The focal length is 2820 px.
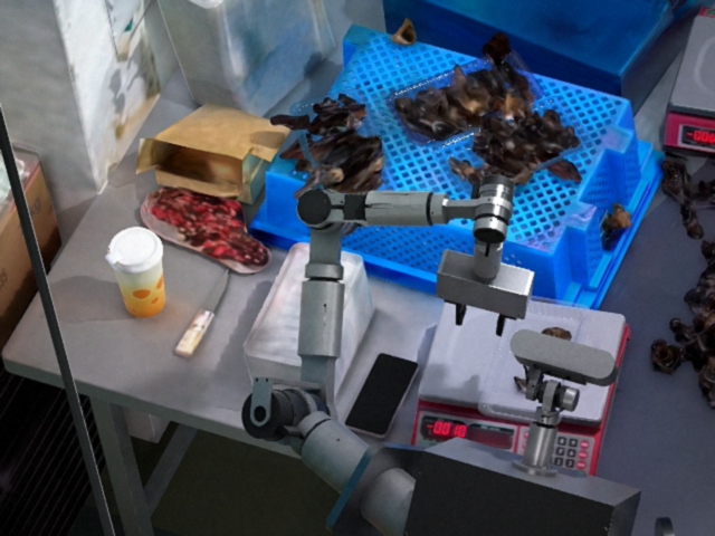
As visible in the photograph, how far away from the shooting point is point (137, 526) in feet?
17.06

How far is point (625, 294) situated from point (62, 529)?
1288mm

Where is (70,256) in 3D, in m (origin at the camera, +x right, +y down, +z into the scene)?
(-0.498, -0.020, 4.889)

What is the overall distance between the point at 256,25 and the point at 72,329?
0.63 m

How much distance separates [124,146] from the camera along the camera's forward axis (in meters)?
5.02

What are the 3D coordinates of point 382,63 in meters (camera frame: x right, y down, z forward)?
(0.044, -0.356, 4.892)

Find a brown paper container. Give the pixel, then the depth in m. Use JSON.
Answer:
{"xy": [234, 151], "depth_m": 4.842}

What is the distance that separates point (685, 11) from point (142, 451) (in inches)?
55.35

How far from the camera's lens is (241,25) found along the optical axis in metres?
4.90

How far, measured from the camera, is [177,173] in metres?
4.91

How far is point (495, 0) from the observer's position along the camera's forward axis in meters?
4.96

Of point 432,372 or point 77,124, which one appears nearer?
point 432,372

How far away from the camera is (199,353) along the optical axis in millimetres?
4732

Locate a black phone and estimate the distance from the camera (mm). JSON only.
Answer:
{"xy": [380, 411], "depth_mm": 4614}

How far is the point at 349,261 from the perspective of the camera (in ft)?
15.28

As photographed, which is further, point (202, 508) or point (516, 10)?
point (202, 508)

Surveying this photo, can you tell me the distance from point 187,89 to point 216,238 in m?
0.40

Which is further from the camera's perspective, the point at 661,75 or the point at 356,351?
the point at 661,75

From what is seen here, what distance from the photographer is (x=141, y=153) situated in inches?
192.62
